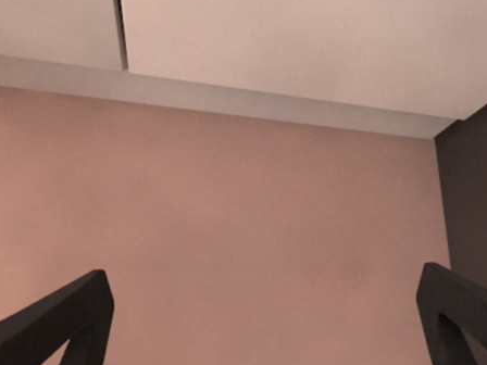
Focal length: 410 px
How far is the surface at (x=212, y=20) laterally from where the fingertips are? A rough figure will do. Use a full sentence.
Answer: The lateral move that lines the hand up with the surface at (x=212, y=20) is 4 centimetres left.
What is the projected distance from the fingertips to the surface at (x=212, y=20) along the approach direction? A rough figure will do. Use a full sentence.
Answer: In the pointing direction, the distance still to close between the jaws and the surface at (x=212, y=20) is 31 centimetres.
